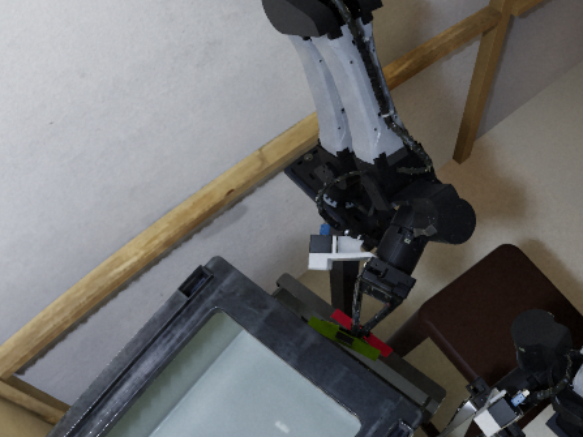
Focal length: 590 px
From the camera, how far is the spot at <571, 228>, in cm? From where the picture was taken, the spot at <571, 228> is about 152.9 cm away.
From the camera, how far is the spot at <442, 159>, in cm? From where the picture was taken, the spot at <442, 159> is about 163.4 cm away.
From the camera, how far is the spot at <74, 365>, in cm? From where the picture was taken, the spot at <74, 365> is about 107.9 cm away.
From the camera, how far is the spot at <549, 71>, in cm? From where the picture was taken, the spot at <549, 71> is about 171.6 cm away.
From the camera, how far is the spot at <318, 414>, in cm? From where the picture was taken, the spot at <318, 414> is about 74.7 cm away.
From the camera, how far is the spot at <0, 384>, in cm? From where the picture was taken, the spot at <0, 384> is about 87.9 cm away.
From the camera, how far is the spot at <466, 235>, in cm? In this image, the depth of the spot at <466, 235> is roughly 69.7 cm.
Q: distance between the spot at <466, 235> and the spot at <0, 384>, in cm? In the real scene, the spot at <466, 235> and the spot at <0, 384> are separated by 76.3 cm, point to point.
